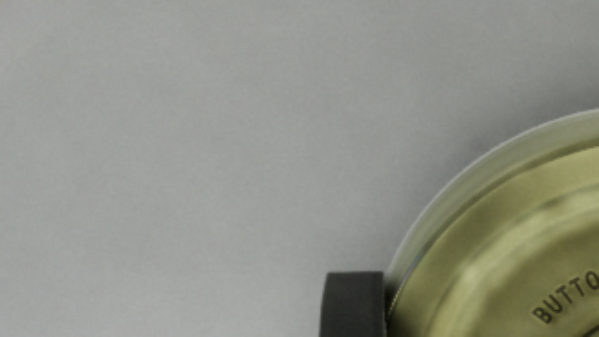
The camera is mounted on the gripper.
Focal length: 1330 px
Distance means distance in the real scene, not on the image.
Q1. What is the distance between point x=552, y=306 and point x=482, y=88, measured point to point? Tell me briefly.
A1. The distance is about 4 cm.

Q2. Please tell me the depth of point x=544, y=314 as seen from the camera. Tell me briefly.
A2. Maybe 15 cm.

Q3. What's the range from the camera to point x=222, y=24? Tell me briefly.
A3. Roughly 18 cm.

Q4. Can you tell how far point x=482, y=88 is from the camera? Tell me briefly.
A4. Estimated at 18 cm.

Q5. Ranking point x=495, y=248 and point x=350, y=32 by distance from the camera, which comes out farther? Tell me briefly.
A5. Point x=350, y=32 is farther.

